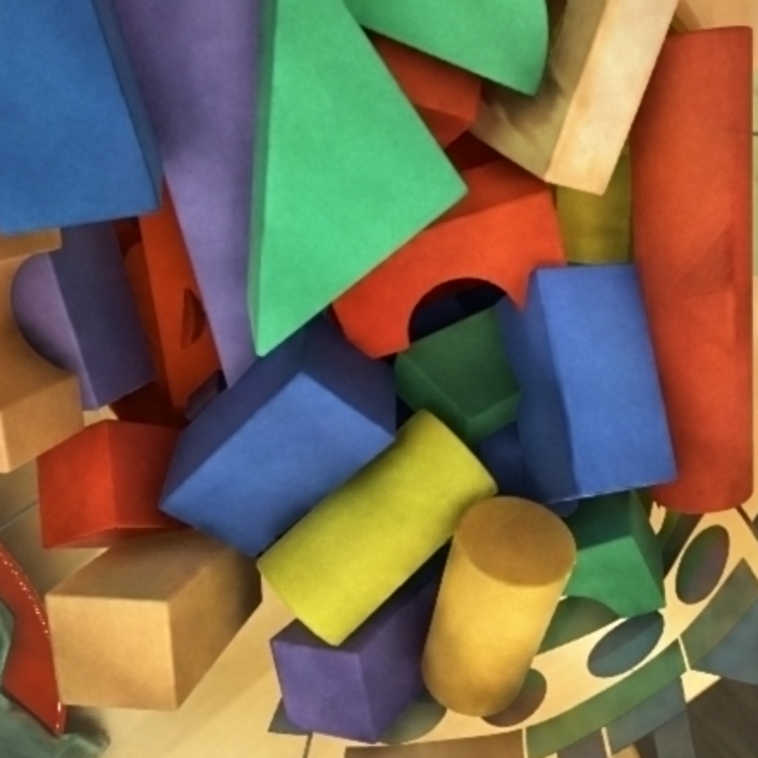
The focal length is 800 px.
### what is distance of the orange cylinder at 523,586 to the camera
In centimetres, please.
23.4 cm

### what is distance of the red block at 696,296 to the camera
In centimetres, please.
24.8 cm

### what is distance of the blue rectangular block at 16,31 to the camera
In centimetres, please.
16.3 cm

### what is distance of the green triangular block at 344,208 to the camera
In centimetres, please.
20.6 cm

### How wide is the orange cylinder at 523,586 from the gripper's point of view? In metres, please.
0.037 m

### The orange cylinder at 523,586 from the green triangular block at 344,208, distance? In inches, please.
4.5 in

